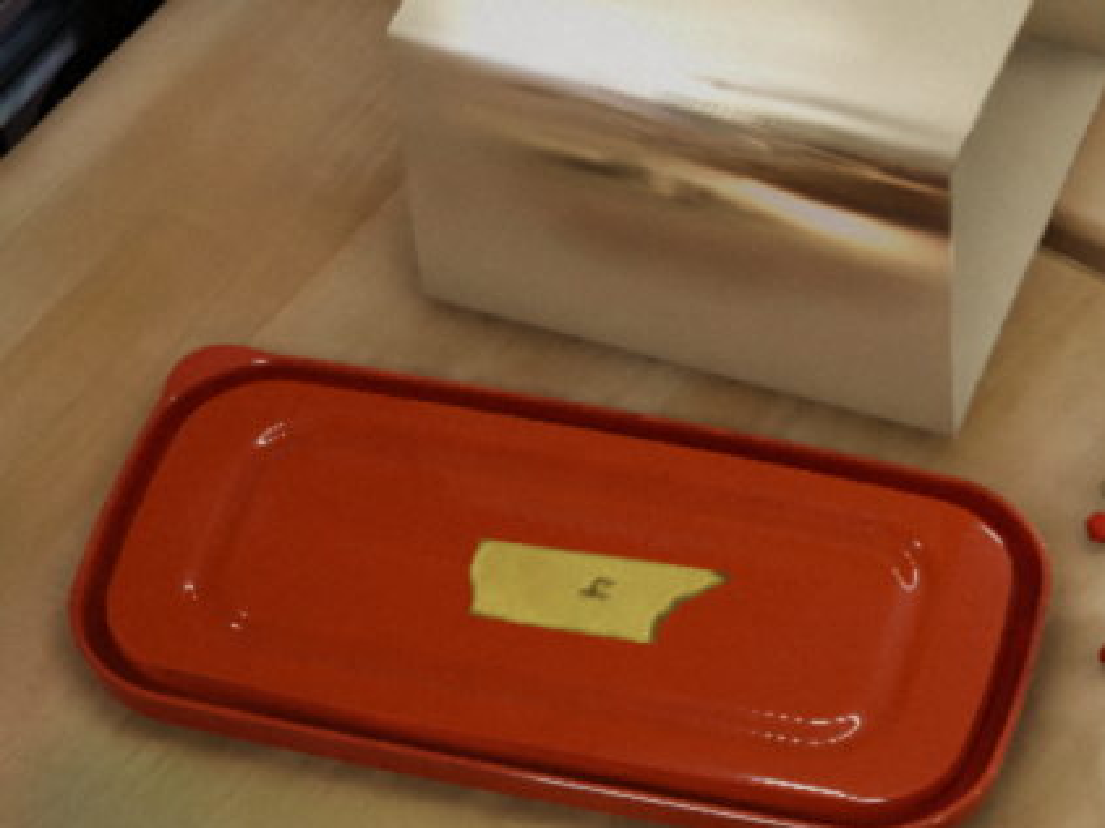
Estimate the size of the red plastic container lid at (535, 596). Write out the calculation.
Real span ≈ 24.3 cm
Endpoints: (99, 515), (1026, 689)
Span in pixels = sqrt((1026 - 99)^2 + (689 - 515)^2) = 943 px
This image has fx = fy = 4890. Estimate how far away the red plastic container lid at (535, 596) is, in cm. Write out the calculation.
Distance = focal length * real span / span in pixels = 4890 * 24.3 / 943 = 126.0 cm
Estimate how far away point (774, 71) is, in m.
1.22
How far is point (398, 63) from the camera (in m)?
1.23
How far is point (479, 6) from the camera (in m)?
1.23
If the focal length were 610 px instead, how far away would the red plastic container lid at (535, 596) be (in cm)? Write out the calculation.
Distance = focal length * real span / span in pixels = 610 * 24.3 / 943 = 15.7 cm
